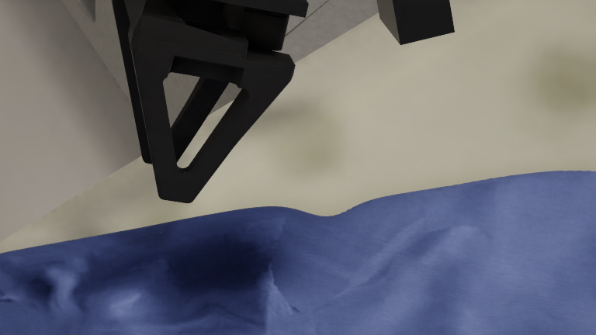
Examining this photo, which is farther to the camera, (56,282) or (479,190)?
(479,190)

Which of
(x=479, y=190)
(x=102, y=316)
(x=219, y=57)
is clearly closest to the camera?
(x=219, y=57)

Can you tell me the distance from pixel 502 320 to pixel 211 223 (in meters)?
0.137

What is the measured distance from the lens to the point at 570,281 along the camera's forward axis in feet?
2.532

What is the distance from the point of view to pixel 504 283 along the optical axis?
0.767 metres

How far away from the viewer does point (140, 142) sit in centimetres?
77.2

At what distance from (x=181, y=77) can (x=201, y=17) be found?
61.7 cm

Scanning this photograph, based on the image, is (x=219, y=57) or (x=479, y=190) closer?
(x=219, y=57)

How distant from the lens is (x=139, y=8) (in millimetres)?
701

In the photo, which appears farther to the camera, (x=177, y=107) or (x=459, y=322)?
(x=177, y=107)

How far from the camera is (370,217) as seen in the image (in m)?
0.790

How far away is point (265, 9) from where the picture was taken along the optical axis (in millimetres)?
684

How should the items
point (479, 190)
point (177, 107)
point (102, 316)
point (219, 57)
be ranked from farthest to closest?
point (177, 107), point (479, 190), point (102, 316), point (219, 57)

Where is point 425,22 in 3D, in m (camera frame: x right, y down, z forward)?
(0.054, -0.062, 0.730)

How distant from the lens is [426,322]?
74.8 cm

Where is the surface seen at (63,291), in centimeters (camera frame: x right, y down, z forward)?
(-10.2, 5.4, 74.7)

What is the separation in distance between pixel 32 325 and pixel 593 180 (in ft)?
0.897

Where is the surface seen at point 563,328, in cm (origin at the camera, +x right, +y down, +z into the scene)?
(11.5, 7.0, 75.1)

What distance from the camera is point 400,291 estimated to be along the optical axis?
2.493 ft

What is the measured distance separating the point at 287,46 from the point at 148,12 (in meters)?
0.613

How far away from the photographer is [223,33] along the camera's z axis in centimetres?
70.1

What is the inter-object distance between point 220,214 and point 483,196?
124 millimetres

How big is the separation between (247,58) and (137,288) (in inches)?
4.74
